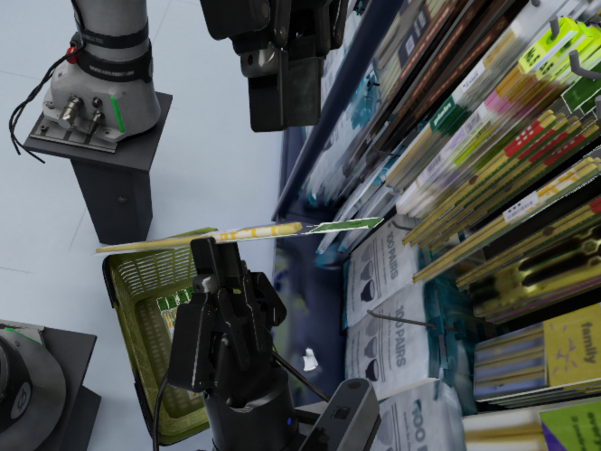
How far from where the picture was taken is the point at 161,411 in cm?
69.2

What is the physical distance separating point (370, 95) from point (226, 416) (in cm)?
80.7

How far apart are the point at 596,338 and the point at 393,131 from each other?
469 mm

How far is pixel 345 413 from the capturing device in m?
0.294

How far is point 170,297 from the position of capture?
917 mm

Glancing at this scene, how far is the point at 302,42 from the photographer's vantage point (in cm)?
22.3

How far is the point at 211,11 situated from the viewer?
15.7 centimetres

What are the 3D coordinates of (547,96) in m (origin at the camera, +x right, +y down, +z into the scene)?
(0.224, -0.120, 0.414)

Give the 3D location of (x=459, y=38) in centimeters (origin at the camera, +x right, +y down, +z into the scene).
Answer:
(20.9, -26.7, 59.9)

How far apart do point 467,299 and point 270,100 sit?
0.548m

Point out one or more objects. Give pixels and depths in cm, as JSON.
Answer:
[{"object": "green chopstick pack", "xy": [281, 230], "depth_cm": 22.3}]

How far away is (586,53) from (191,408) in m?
0.910

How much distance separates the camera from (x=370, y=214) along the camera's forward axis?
80.3 centimetres

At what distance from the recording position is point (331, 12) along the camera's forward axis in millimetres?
244

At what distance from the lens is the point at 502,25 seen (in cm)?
59.9
